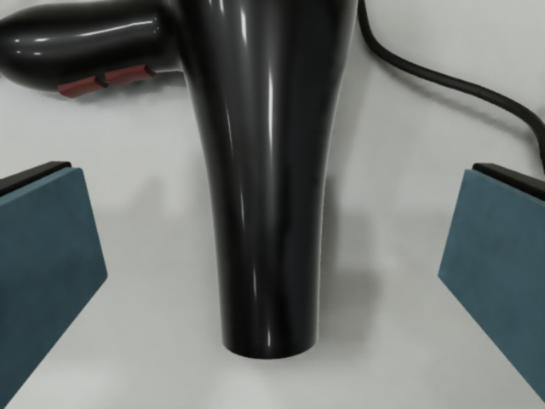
Q1. Is point x=273, y=371 less than 30 centimetres away from where the picture was taken? (Y/N)
A1. Y

Q2. For this image, is point x=215, y=158 less than 6.5 centimetres away from the camera? (Y/N)
A2. N

Q3. Tell me whether point x=100, y=223 is closer to the camera than point x=174, y=46. (Y/N)
A3. N

Q4. the depth at the black hair dryer power cord at x=537, y=129? (in cm)
A4. 16.0 centimetres

Q5. Depth to point x=223, y=47, please. (in cm)
A5. 10.8 centimetres

